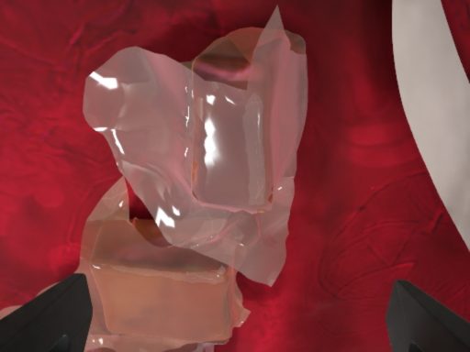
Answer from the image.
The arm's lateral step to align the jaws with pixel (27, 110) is 4 inches to the left.
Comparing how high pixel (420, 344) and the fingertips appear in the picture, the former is lower.
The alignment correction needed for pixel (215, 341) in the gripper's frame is 1 inch to the left and 5 inches down.
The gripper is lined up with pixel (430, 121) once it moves 3 inches to the right and 0 inches up.
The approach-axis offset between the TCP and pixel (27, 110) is 5 inches.
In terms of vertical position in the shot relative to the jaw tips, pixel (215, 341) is further down.
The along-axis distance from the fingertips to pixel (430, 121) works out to 4 inches.
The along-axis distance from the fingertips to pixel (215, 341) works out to 3 inches.
